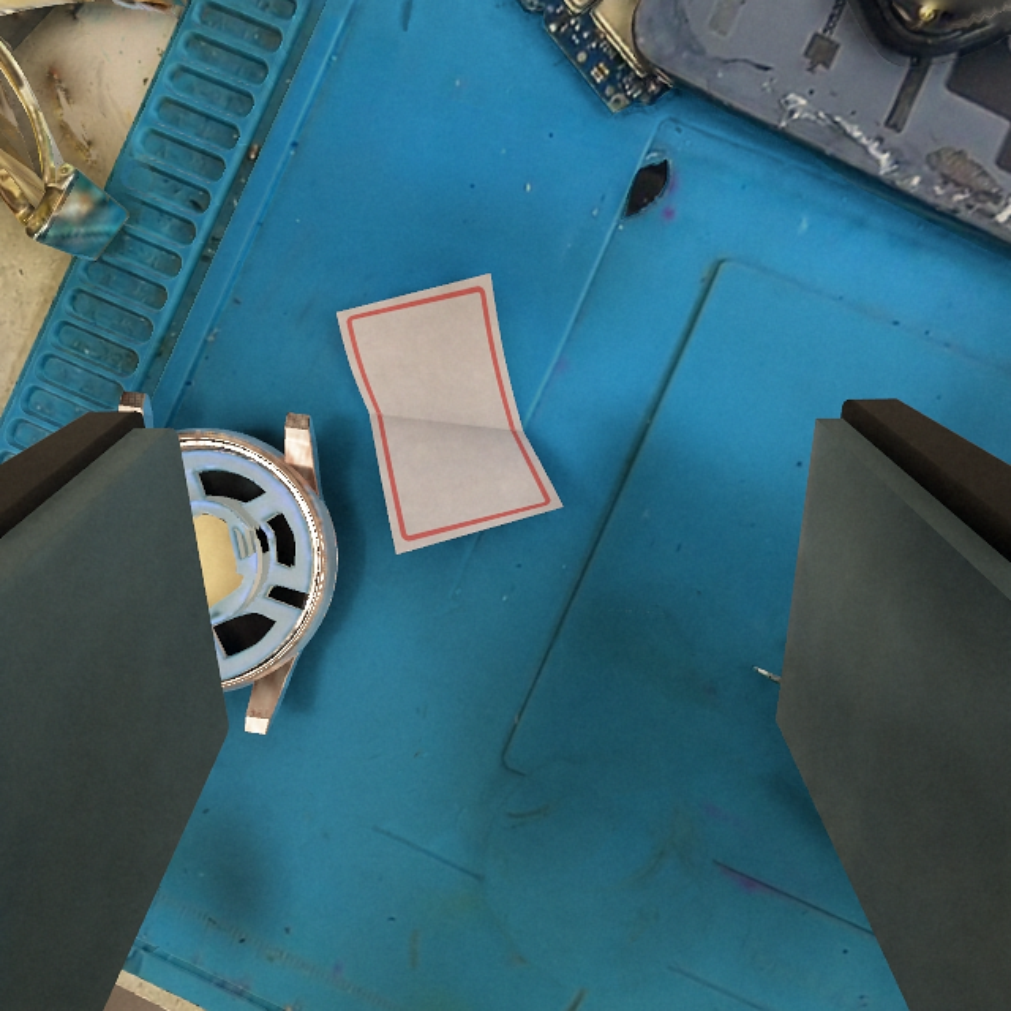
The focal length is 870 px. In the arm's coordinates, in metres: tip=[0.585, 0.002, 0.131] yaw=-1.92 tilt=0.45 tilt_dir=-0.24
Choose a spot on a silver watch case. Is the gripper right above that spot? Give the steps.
Silver watch case: at (267, 683)
Going straight down, the gripper lands at: (525, 558)
Error right in the picture ≈ -0.043 m
Error up in the picture ≈ -0.020 m
Picture right, in the arm's axes = (cos(yaw), sin(yaw)) = (cos(-1.92), sin(-1.92)) = (-0.342, -0.940)
Picture up, in the arm's axes = (-sin(yaw), cos(yaw)) = (0.940, -0.342)
Move = error right × picture right + error up × picture up = -0.043 × (-0.342, -0.940) + (-0.020) × (0.940, -0.342) = (-0.004, 0.047) m
New position = tip + move = (0.585, 0.002) + (-0.004, 0.047) = (0.581, 0.049) m
Distance to move = √((-0.004)² + 0.047²) = 0.047 m
Lined up (within 0.02 m)? 0.047 ≥ 0.02, so no
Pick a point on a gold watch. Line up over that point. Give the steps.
Gold watch: at (59, 202)
Going straight down, the gripper lands at: (525, 558)
Error right in the picture ≈ -0.073 m
Error up in the picture ≈ 0.057 m
Picture right, in the arm's axes = (cos(yaw), sin(yaw)) = (cos(-1.92), sin(-1.92)) = (-0.342, -0.940)
Picture up, in the arm's axes = (-sin(yaw), cos(yaw)) = (0.940, -0.342)
Move = error right × picture right + error up × picture up = -0.073 × (-0.342, -0.940) + 0.057 × (0.940, -0.342) = (0.079, 0.049) m
New position = tip + move = (0.585, 0.002) + (0.079, 0.049) = (0.664, 0.051) m
Distance to move = √(0.079² + 0.049²) = 0.093 m
Already lined up (within 0.02 m)? 0.093 ≥ 0.02, so no
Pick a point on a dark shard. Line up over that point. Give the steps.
Dark shard: at (645, 195)
Going straight down, the gripper lands at: (525, 558)
Error right in the picture ≈ 0.021 m
Error up in the picture ≈ 0.063 m
Picture right, in the arm's axes = (cos(yaw), sin(yaw)) = (cos(-1.92), sin(-1.92)) = (-0.342, -0.940)
Picture up, in the arm's axes = (-sin(yaw), cos(yaw)) = (0.940, -0.342)
Move = error right × picture right + error up × picture up = 0.021 × (-0.342, -0.940) + 0.063 × (0.940, -0.342) = (0.052, -0.041) m
New position = tip + move = (0.585, 0.002) + (0.052, -0.041) = (0.637, -0.039) m
Distance to move = √(0.052² + (-0.041)²) = 0.066 m
Already lined up (within 0.02 m)? 0.066 ≥ 0.02, so no
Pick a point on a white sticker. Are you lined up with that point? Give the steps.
White sticker: at (458, 365)
Going straight down, the gripper lands at: (525, 558)
Error right in the picture ≈ -0.011 m
Error up in the picture ≈ 0.034 m
Picture right, in the arm's axes = (cos(yaw), sin(yaw)) = (cos(-1.92), sin(-1.92)) = (-0.342, -0.940)
Picture up, in the arm's axes = (-sin(yaw), cos(yaw)) = (0.940, -0.342)
Move = error right × picture right + error up × picture up = -0.011 × (-0.342, -0.940) + 0.034 × (0.940, -0.342) = (0.036, -0.001) m
New position = tip + move = (0.585, 0.002) + (0.036, -0.001) = (0.621, 0.001) m
Distance to move = √(0.036² + (-0.001)²) = 0.036 m
Lined up (within 0.02 m)? 0.036 ≥ 0.02, so no
